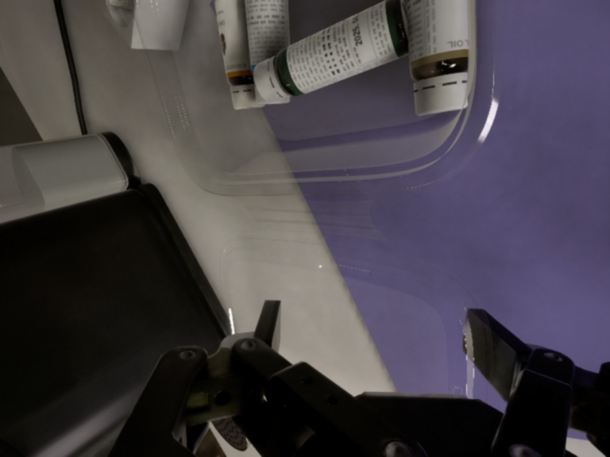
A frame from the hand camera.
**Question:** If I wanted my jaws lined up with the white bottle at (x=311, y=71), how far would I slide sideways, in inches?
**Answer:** Left 1.1 inches.

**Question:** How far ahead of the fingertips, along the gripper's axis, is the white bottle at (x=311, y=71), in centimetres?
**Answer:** 1.3 centimetres.

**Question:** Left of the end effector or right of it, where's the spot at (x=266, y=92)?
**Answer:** Left.

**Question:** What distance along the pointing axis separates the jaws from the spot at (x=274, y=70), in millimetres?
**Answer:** 22 millimetres.

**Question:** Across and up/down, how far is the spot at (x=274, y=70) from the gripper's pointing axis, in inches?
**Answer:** Left 1.9 inches / up 4.7 inches.

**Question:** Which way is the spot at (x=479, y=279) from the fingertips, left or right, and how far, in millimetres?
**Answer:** Right 62 millimetres.

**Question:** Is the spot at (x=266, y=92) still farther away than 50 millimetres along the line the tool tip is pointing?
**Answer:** No.

